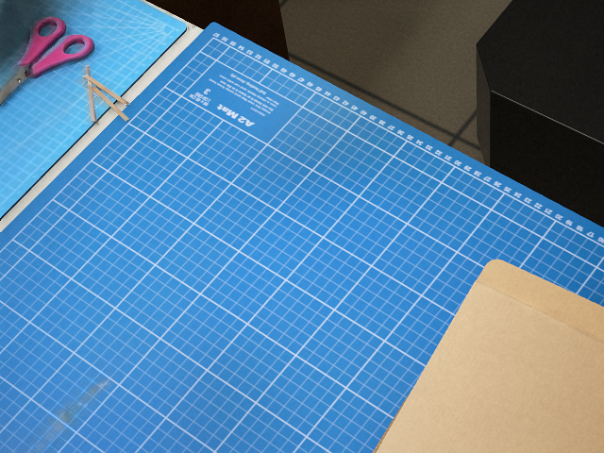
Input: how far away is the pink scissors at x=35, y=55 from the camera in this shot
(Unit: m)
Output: 1.27 metres
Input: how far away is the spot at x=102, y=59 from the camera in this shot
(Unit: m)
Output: 1.27 metres
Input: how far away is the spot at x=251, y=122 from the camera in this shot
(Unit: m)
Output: 1.21 metres
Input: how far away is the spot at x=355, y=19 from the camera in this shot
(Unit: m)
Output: 2.26 metres
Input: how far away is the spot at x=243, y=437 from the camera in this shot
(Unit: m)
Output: 1.04 metres
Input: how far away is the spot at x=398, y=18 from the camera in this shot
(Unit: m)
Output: 2.25 metres
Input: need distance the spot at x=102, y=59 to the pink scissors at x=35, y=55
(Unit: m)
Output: 0.06 metres
